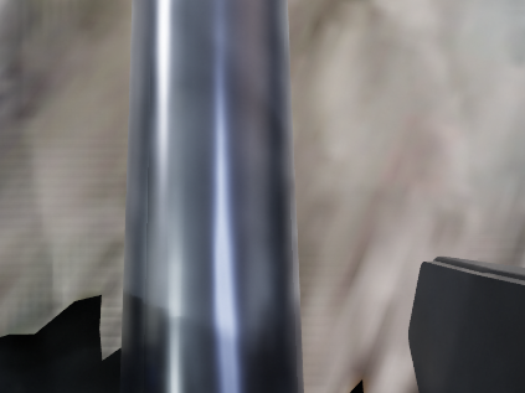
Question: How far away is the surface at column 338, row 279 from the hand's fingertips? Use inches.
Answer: Close to 2.7 in.

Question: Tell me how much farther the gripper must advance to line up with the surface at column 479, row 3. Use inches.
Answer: 3.6 in ahead.

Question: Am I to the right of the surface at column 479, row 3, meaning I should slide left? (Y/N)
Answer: N

